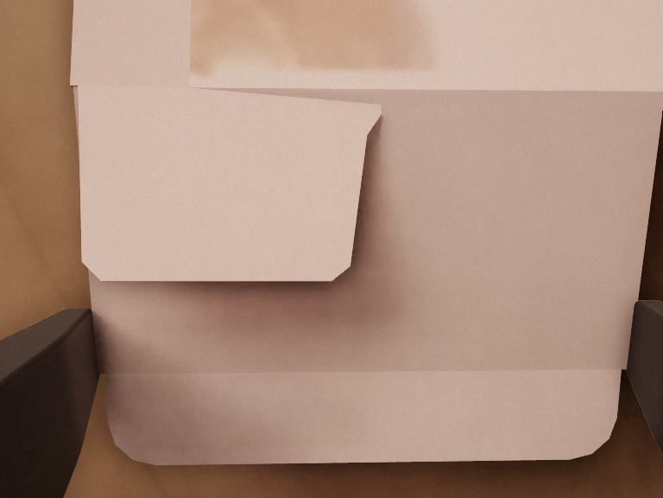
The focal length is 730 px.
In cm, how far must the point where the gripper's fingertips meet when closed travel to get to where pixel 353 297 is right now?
0.8

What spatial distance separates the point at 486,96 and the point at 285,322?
43 mm

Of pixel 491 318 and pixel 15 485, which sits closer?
pixel 15 485

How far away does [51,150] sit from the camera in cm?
12.7

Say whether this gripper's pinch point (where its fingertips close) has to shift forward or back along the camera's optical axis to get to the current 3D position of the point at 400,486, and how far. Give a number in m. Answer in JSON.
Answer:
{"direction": "forward", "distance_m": 0.024}

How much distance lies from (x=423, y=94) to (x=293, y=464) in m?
0.074

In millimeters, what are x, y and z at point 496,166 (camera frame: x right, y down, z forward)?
(23, -12, 103)

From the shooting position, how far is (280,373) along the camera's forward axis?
0.110m

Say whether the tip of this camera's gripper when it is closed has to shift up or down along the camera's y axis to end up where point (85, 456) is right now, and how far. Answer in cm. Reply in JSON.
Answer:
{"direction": "down", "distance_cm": 2.3}

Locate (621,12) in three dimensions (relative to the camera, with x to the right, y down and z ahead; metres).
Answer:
(0.041, -0.033, 0.103)

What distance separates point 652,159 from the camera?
104 mm

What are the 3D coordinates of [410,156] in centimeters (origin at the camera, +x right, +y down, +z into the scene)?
(1.1, -1.3, 10.2)

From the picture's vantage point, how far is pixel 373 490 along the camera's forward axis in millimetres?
137

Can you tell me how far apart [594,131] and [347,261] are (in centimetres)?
4.0

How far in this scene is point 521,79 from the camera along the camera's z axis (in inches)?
3.96

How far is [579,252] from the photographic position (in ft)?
0.352

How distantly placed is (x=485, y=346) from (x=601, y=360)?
1.8cm

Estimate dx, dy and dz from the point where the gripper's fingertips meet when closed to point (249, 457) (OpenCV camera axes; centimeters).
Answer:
(-1.7, 1.9, 0.0)

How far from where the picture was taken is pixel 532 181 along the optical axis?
10.4 centimetres

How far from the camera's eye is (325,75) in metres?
0.100

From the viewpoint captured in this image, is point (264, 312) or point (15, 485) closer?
point (15, 485)

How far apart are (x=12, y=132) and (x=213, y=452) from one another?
2.57 inches

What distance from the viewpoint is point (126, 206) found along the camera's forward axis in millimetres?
96

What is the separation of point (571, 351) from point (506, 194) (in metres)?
0.027
